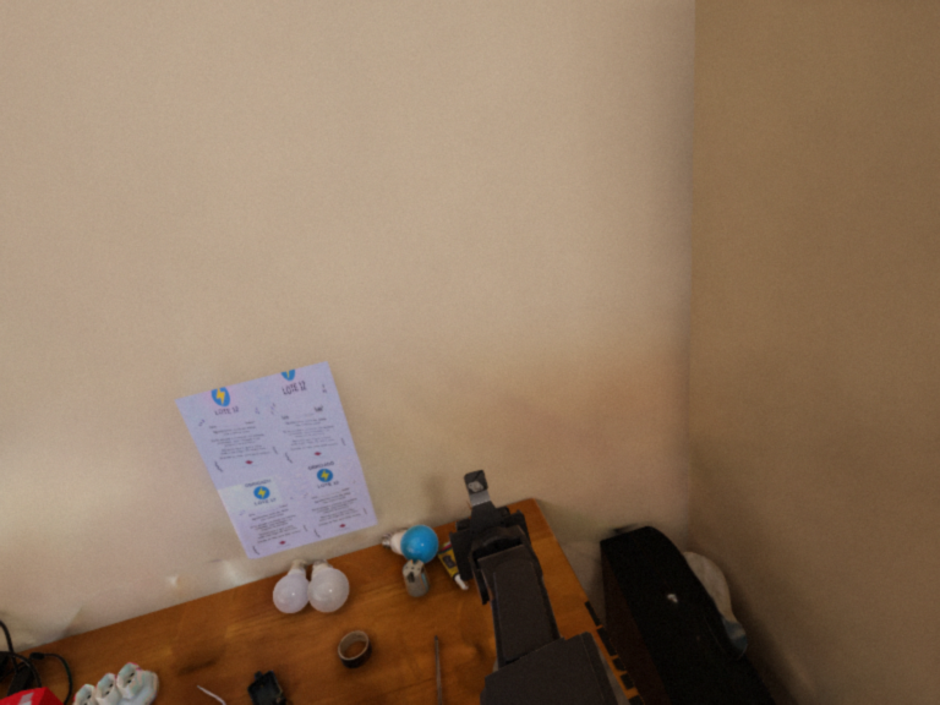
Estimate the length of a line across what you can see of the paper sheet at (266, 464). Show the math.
Real span ≈ 20.7 cm
Edges: (213, 481), (352, 438)
Span in pixels = √((352 − 213)² + (481 − 438)²) = 145 px
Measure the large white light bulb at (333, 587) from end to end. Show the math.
Real span ≈ 5.7 cm
Edges: (309, 583), (348, 590)
Span in pixels = √((348 − 309)² + (590 − 583)²) = 40 px
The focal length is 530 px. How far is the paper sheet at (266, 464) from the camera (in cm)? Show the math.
Distance from the camera = focal length × real span / span in pixels = 530 × 20.7 / 145 = 75.7 cm
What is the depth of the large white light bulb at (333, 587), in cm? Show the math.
Distance from the camera = focal length × real span / span in pixels = 530 × 5.7 / 40 = 75.5 cm
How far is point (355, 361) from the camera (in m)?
0.747
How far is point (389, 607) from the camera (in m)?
0.773
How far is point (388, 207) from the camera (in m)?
0.672
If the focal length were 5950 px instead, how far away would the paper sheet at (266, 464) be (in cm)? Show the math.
Distance from the camera = focal length × real span / span in pixels = 5950 × 20.7 / 145 = 849.4 cm
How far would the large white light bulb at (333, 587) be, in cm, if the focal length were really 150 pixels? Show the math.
Distance from the camera = focal length × real span / span in pixels = 150 × 5.7 / 40 = 21.4 cm
